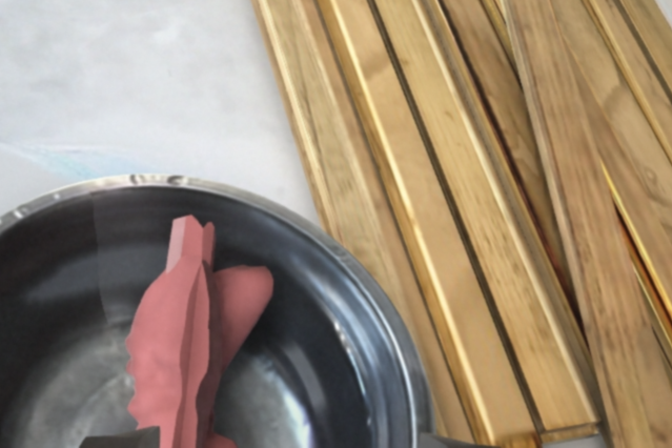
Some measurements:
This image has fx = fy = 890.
(1) Which is closer to the gripper's fingertips, the light brown wooden stick at pixel (613, 347) or the wooden slat at pixel (412, 42)?
Solution: Closest is the light brown wooden stick.
(2) What planar nudge makes the fingers point straight at the pink cloth at pixel (171, 316)?
Solution: 4.0 centimeters left and 1.8 centimeters up, roughly.
(3) how do i move the hand so it points straight at point (98, 277), left/right and up/down
Solution: 7.6 centimeters left and 2.6 centimeters up, then it's aligned.
(4) how far forward must the claw go to be level with the pink cloth at pixel (171, 316)
Solution: Still 8.9 centimeters.
(5) Point (61, 350), left of the hand or right of it?
Solution: Should be left.
(6) After a 10 centimeters push forward along its pointing axis, is the end effector still shy of point (98, 277)? Yes or no?
Solution: Yes.
